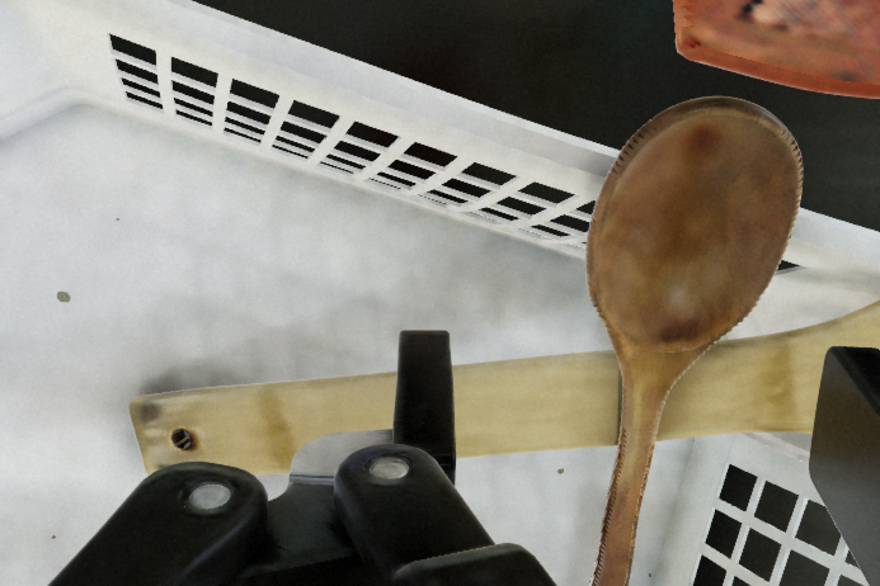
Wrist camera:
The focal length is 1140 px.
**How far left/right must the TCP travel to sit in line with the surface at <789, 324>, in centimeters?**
Right 7.0cm.

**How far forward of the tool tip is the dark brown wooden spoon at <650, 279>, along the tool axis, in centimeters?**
7.6cm.

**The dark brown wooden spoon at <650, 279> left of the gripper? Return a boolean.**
False

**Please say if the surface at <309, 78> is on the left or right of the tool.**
Left.

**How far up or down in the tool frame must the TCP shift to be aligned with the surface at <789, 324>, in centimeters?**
Down 5.2cm.

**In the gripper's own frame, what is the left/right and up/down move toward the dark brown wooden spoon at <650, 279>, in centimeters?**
Right 1.7cm, down 1.2cm.

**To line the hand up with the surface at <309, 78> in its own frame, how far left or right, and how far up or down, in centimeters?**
Left 5.5cm, up 3.2cm.

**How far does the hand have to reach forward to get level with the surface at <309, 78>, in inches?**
2.8in.

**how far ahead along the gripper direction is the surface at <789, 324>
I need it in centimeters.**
14.6cm.

